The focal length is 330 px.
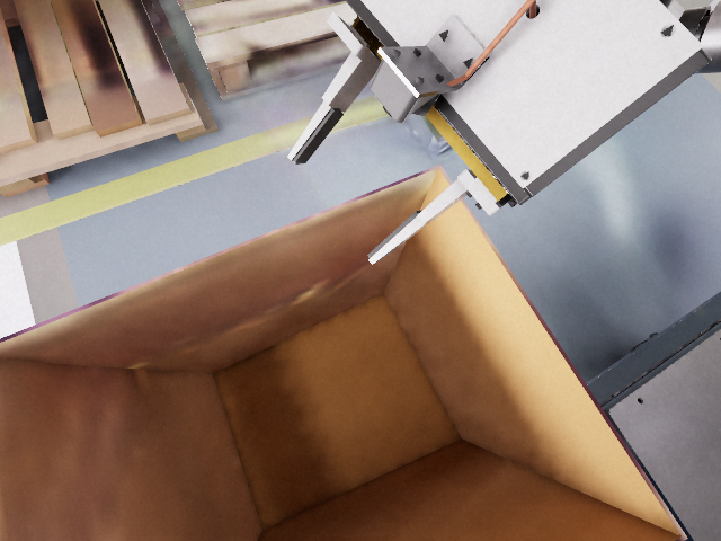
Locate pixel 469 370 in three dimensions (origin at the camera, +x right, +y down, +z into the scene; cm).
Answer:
(19.5, 17.7, 56.9)

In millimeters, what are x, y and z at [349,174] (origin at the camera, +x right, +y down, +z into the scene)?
(-30, -310, 1054)

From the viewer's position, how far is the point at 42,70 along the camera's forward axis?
37.11 inches

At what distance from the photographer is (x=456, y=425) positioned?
0.799m

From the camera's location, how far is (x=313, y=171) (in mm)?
1049

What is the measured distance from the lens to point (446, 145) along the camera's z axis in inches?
40.25

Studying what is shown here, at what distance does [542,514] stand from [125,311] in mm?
529

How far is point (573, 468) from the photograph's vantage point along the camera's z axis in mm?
388

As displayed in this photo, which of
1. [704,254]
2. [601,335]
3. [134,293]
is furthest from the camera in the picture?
[704,254]

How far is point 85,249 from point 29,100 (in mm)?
574

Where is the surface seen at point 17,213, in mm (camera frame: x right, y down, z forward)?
(-944, -157, 950)

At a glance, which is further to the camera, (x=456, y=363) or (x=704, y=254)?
(x=704, y=254)

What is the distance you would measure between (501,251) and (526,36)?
930 millimetres

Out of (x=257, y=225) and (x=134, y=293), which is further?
(x=257, y=225)

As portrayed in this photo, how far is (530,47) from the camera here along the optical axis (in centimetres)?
14.0

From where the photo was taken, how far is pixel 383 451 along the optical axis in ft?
2.601

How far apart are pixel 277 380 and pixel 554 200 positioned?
103.0 centimetres

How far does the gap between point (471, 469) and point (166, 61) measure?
1303 millimetres

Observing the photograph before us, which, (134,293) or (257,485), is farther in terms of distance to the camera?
(257,485)

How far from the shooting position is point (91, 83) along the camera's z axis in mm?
937

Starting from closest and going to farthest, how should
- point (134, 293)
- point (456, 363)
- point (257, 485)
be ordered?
point (134, 293) < point (456, 363) < point (257, 485)

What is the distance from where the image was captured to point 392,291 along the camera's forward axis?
82.2cm

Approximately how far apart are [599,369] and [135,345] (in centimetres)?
108.5
